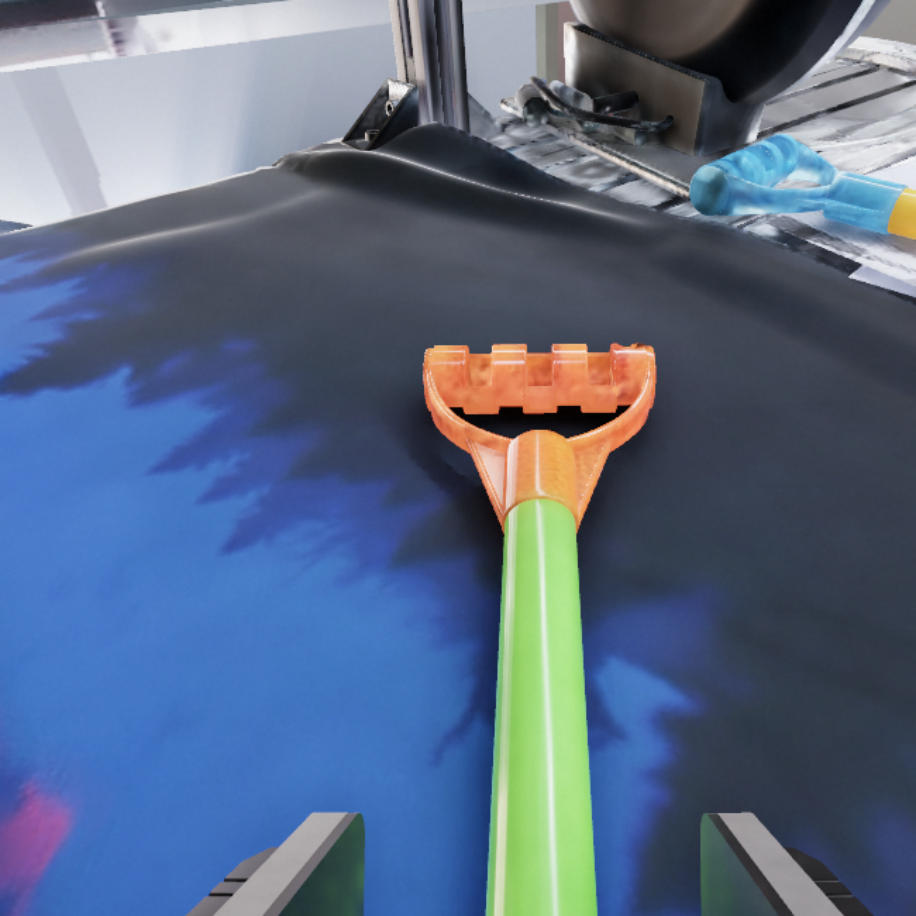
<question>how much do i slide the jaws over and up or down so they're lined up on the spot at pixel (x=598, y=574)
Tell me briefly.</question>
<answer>Needs 17 mm right and 44 mm up to point at the spot at pixel (x=598, y=574).</answer>
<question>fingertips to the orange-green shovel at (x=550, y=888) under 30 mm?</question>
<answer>Yes</answer>
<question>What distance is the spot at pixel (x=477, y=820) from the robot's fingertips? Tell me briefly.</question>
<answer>I'd put it at 53 mm.</answer>
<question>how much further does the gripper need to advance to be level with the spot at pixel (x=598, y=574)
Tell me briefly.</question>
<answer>97 mm along the approach axis.</answer>
